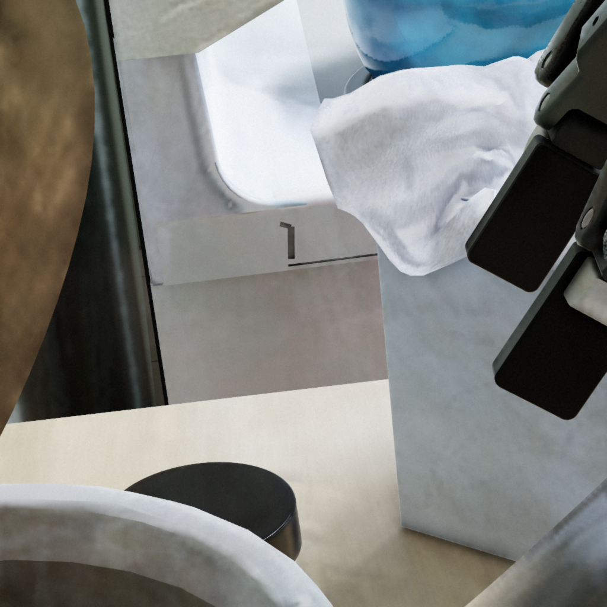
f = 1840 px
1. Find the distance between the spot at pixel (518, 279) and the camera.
Roughly 479 mm.
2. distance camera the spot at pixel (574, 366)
Roughly 409 mm from the viewpoint.
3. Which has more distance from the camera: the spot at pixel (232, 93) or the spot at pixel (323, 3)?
The spot at pixel (323, 3) is more distant.
